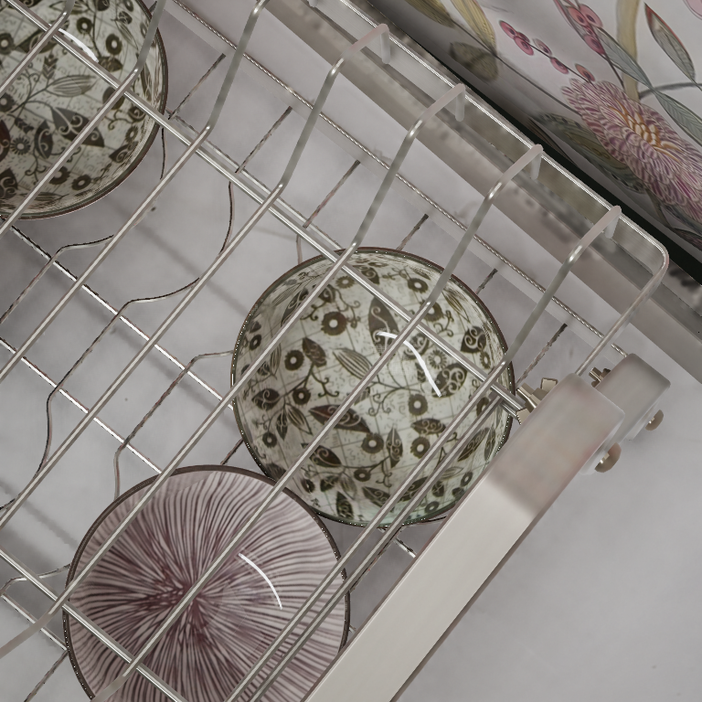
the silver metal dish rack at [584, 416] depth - 662 millimetres
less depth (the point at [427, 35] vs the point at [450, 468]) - the point at [450, 468]
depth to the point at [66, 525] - 1064 millimetres
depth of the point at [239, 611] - 1006 millimetres
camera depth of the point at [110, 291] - 1081 millimetres
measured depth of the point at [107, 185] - 986 millimetres
